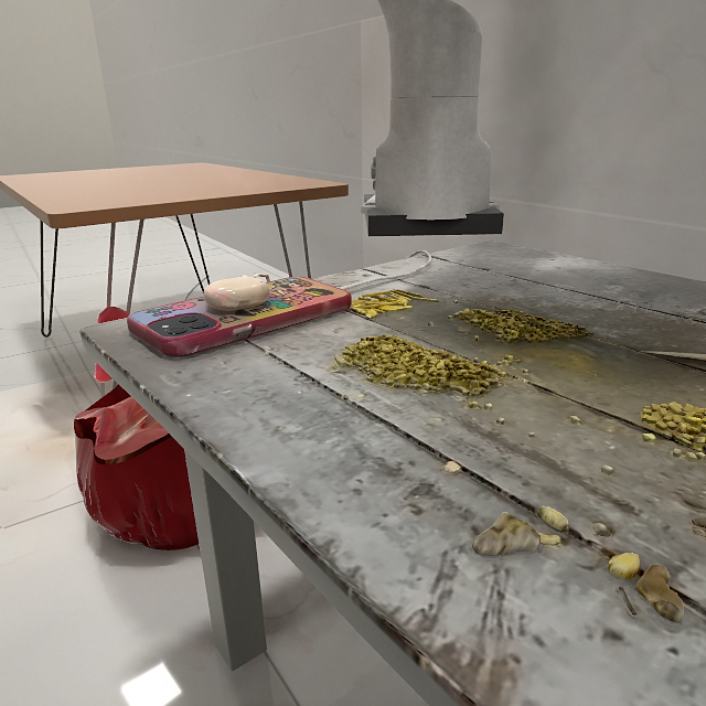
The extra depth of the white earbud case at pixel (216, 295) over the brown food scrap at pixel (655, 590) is twenty-two centimetres.
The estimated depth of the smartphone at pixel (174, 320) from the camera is thirty-nine centimetres.
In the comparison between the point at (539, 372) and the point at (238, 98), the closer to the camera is the point at (539, 372).
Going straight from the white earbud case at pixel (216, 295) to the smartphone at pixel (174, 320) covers three centimetres.
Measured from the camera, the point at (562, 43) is eighty centimetres away.
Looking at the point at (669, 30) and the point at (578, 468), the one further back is the point at (669, 30).
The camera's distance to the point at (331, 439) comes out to twenty-seven centimetres.
